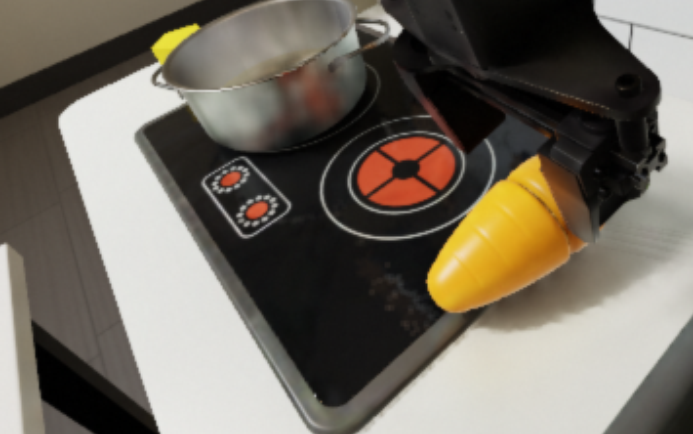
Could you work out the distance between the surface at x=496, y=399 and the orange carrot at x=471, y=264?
4.3 centimeters
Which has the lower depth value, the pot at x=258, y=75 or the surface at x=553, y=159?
the surface at x=553, y=159
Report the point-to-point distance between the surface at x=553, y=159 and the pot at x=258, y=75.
28.4 centimeters
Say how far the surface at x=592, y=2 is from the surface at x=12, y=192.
173.4 centimeters
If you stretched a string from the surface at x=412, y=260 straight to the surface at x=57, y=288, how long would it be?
115.8 centimeters
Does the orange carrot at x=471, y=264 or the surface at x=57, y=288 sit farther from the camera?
the surface at x=57, y=288
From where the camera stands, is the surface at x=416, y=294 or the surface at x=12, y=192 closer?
the surface at x=416, y=294
